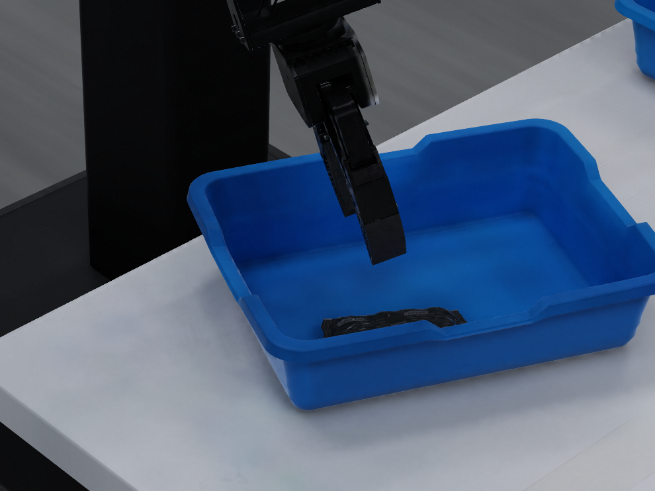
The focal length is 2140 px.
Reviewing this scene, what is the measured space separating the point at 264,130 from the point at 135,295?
760 millimetres

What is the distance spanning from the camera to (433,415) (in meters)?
1.551

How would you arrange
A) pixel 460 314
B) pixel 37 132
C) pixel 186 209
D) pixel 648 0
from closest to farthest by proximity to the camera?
pixel 460 314
pixel 648 0
pixel 186 209
pixel 37 132

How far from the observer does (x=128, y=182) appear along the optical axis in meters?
2.396

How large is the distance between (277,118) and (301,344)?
1.839m

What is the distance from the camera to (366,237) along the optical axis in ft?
4.855

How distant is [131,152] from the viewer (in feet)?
7.766

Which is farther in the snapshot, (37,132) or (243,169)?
(37,132)

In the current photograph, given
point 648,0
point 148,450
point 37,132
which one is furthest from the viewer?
point 37,132

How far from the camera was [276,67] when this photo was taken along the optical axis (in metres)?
3.434

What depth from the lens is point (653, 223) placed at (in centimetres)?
176.1

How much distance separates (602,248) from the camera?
1660 mm

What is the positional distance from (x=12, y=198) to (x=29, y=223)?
51.6 centimetres

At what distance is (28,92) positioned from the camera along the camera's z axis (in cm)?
335.2

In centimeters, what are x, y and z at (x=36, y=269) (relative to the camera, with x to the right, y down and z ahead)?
(-34.3, 2.8, 252.4)

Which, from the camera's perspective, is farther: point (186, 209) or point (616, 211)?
point (186, 209)

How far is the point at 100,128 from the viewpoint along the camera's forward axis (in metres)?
2.394

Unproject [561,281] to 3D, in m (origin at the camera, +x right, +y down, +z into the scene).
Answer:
(0.185, 0.029, 1.686)

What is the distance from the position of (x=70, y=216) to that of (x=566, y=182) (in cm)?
103.3

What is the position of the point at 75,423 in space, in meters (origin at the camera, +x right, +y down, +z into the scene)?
(-0.180, 0.128, 1.533)

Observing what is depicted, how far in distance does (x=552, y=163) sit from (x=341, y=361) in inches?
12.44

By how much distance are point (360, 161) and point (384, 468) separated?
0.220 metres

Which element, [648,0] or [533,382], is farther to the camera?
[648,0]
